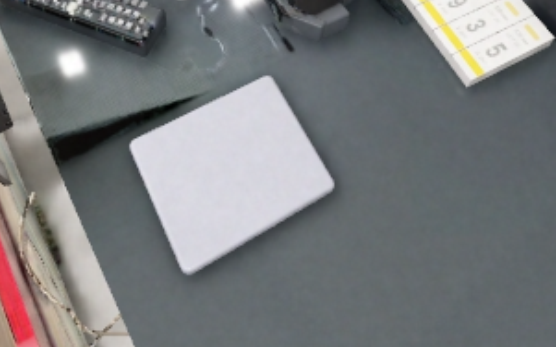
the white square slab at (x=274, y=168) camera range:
54 cm
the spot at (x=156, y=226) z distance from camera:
52 cm
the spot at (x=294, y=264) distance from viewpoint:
51 cm
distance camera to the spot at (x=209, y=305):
50 cm
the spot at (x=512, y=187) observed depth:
55 cm
